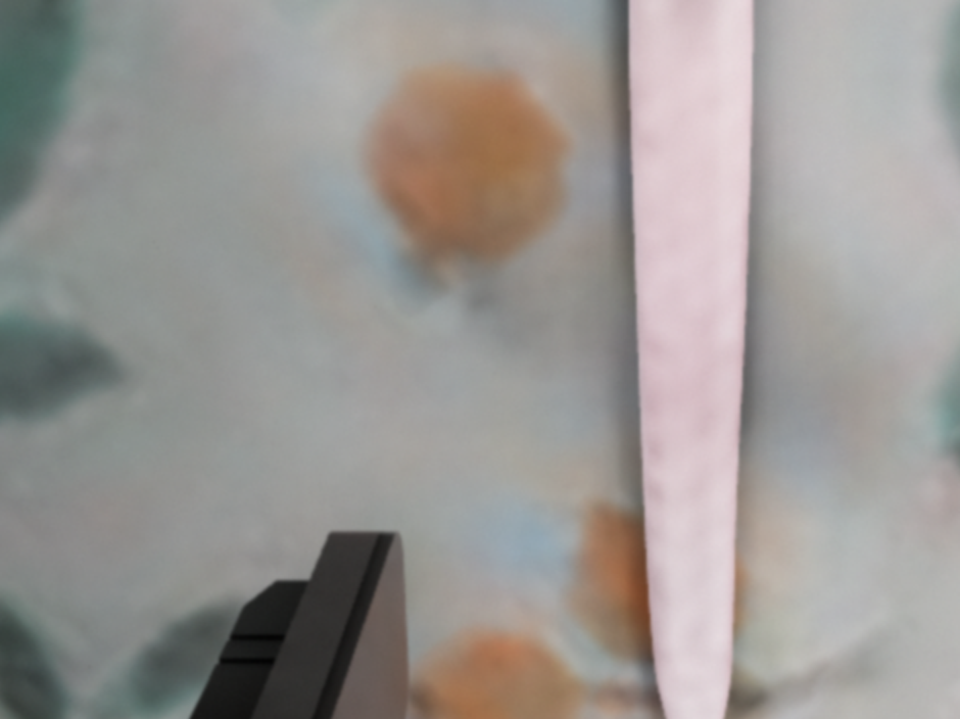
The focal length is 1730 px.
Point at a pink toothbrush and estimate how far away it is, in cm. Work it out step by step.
Pixel: (676, 334)
Endpoints: (634, 265), (745, 265)
Size in the image = 745 - 634 = 111 px
Real size: about 1.3 cm
Depth = focal length * real size / size in the image = 1730 * 1.3 / 111 = 20.3 cm
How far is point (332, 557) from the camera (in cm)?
16.8
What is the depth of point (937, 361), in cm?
21.0
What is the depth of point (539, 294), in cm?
20.8
